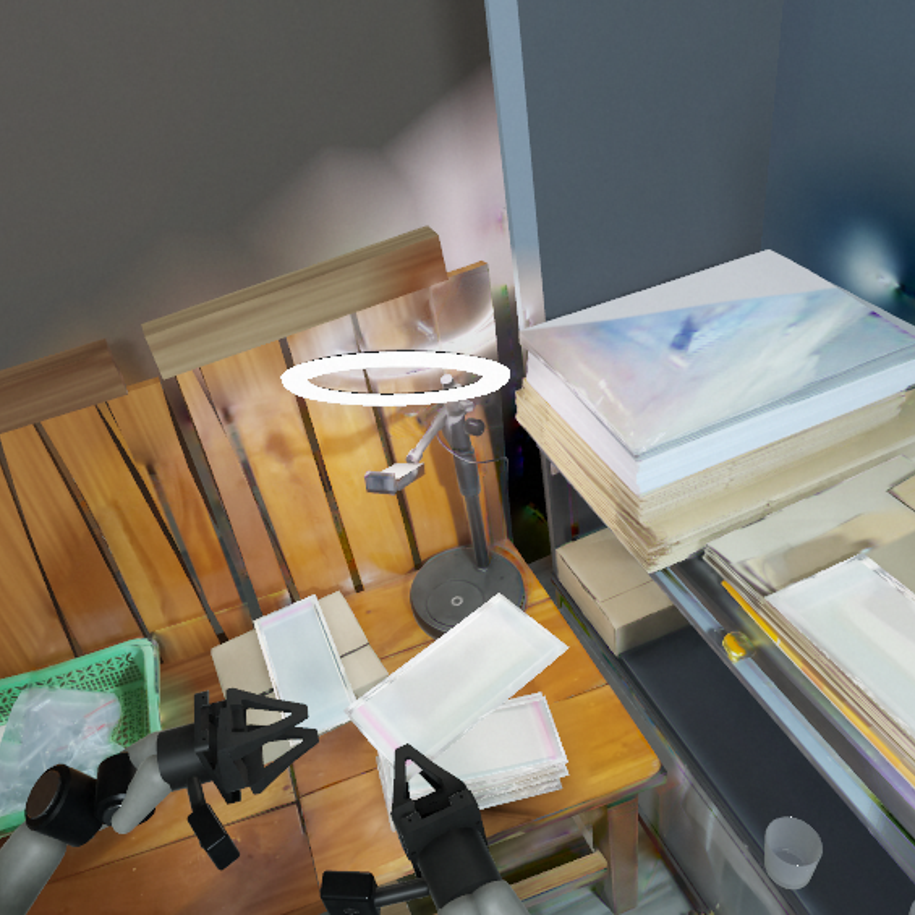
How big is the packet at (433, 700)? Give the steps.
Physical size ≈ 20.2 cm
Opposite edges: (374, 745), (537, 623)
Apparent size = √((537 - 374)² + (745 - 623)²) = 204 px
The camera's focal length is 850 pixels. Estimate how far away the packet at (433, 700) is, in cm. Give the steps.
Depth = focal length × physical size / apparent size = 850 × 20.2 / 204 = 84.2 cm
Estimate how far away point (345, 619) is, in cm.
116.9
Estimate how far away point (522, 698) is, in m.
1.048
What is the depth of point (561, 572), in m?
1.234
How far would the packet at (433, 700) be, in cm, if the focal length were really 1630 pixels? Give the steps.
Depth = focal length × physical size / apparent size = 1630 × 20.2 / 204 = 161.4 cm
